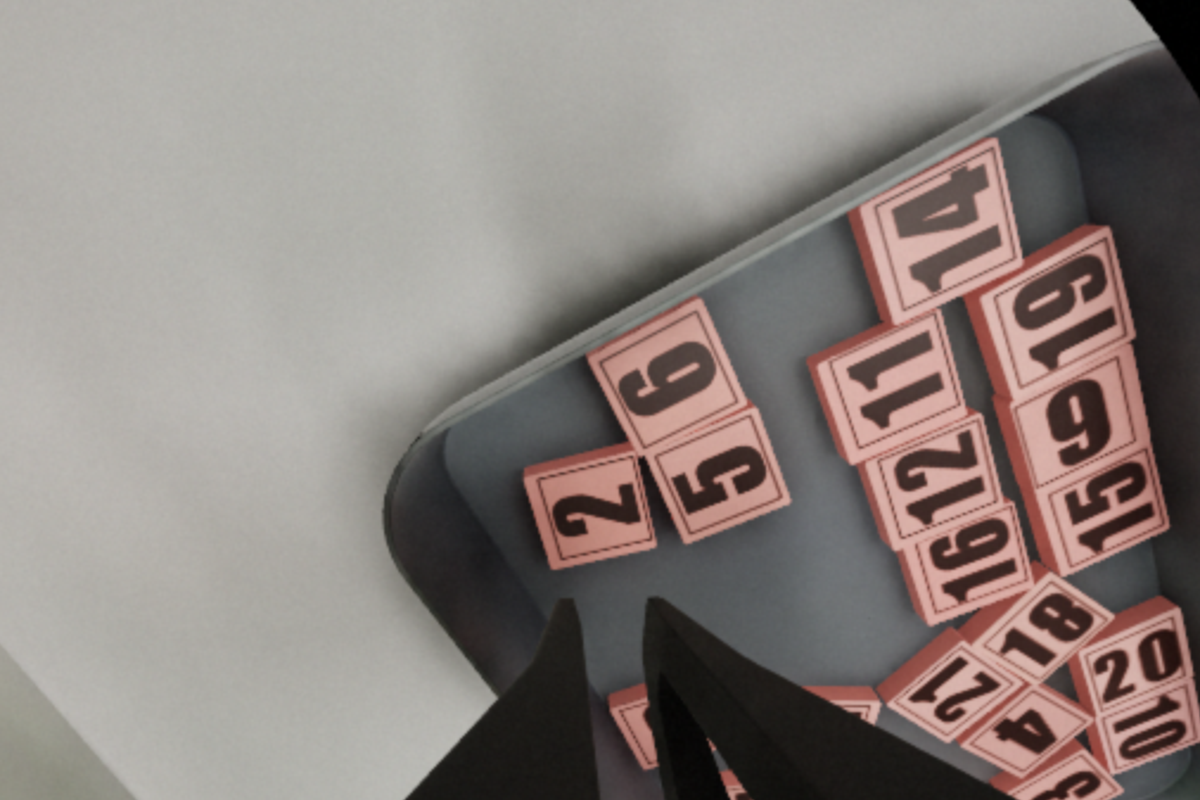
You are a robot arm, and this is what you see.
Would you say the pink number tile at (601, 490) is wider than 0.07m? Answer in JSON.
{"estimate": false}
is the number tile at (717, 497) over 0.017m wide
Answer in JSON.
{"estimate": true}
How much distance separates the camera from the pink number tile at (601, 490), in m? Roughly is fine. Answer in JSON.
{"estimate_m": 0.17}
